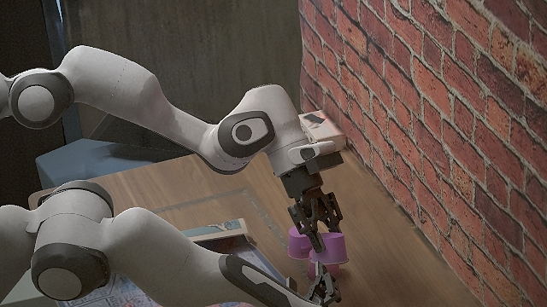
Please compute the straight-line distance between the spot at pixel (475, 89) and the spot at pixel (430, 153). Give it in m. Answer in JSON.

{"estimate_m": 0.3}

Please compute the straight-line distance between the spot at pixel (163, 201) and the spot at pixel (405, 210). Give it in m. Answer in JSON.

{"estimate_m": 0.6}

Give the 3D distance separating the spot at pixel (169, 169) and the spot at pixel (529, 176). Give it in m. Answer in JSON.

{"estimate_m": 1.2}

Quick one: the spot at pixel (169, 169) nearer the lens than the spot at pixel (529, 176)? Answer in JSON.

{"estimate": false}

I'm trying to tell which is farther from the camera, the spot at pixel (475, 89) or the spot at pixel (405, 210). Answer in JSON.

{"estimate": "spot at pixel (405, 210)"}

